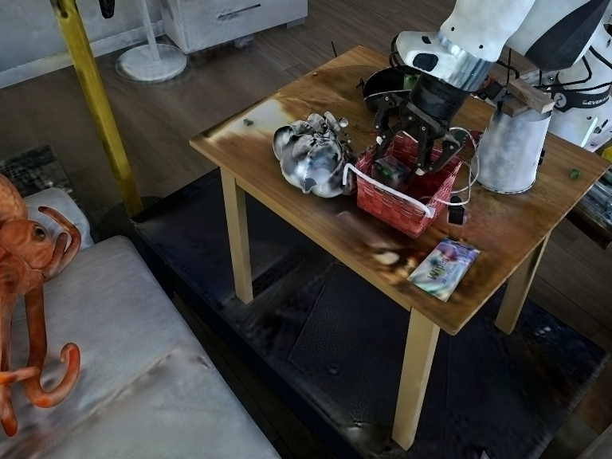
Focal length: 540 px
So how far away from us is the colourful plastic packet at [453, 253] in this picture in centimetres?
81.6 cm

Could you check if the wooden block at [510, 107] is closer to the camera than 40 cm?
No

Is the bucket at [515, 153] set back farther from the camera than the surface at [183, 292]?
No

How far away does the crumpled bag at [309, 146] sit from the point where this was shot in centimetres?
88.4 cm

Depth of the surface at [440, 250] from the viewer in centimetres?
82.0 cm

